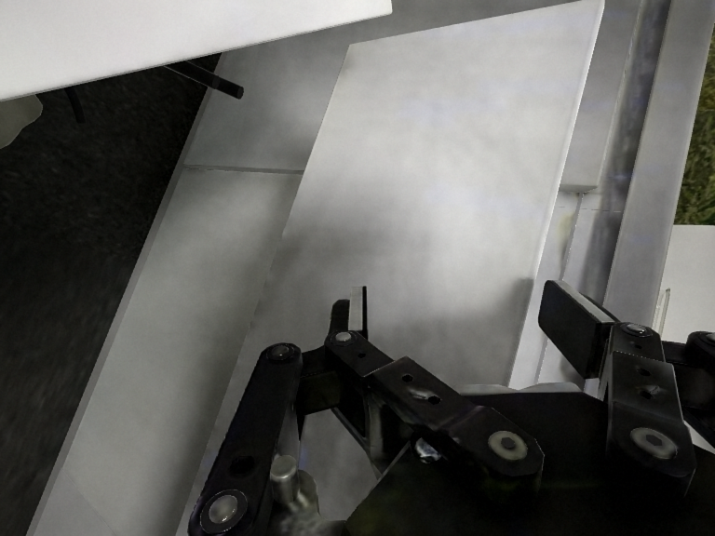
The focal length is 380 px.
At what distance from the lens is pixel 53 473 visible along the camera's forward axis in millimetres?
770

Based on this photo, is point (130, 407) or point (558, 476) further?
point (130, 407)

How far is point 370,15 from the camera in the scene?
180 millimetres

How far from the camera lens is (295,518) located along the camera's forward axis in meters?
0.071

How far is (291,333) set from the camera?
22.3cm

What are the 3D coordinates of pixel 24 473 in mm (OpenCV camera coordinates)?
(-652, 402, 736)

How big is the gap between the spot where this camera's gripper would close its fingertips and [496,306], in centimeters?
2.3

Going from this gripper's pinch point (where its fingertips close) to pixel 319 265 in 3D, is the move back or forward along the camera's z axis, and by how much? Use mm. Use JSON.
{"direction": "forward", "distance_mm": 60}

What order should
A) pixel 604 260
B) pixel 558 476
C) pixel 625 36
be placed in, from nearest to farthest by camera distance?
pixel 558 476 < pixel 604 260 < pixel 625 36

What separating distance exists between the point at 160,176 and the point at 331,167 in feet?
2.455

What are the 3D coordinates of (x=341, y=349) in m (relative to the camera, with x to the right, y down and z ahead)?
(-0.005, 0.023, 0.108)

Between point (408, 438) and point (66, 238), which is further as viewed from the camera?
point (66, 238)

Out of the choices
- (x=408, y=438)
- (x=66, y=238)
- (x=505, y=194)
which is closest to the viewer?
(x=408, y=438)

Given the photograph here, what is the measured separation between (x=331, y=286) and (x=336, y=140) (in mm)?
100

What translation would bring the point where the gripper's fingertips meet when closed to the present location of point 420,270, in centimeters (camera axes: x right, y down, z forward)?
(-0.8, -1.1, 2.6)

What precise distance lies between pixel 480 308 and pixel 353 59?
198mm

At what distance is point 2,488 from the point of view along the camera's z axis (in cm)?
71.1

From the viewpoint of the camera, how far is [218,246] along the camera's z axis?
625 mm

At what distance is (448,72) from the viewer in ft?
0.720

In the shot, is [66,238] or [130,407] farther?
[66,238]

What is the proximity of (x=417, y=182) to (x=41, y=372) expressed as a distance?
86.6 cm

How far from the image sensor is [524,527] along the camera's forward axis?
62 millimetres

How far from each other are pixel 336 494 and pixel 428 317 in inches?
3.80

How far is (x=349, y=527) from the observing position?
64 mm

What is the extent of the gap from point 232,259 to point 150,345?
0.218 meters

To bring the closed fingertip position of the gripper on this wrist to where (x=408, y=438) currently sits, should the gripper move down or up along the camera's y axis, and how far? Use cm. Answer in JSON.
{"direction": "down", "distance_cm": 3.3}

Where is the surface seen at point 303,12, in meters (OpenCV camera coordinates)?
(-0.021, -0.100, 0.146)
